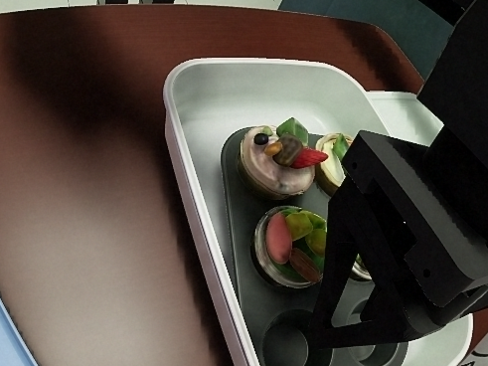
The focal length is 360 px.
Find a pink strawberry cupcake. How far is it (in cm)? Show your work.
Location: (274, 155)
Opposite edges: (250, 130), (308, 188)
Apparent span = √((308 − 250)² + (188 − 130)²) = 82 px
Physical span ≈ 7.6 cm
Distance = focal length × physical span / apparent span = 360 × 7.6 / 82 = 33.4 cm
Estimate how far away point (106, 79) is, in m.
0.39
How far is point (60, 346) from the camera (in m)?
0.24
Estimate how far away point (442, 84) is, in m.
0.09
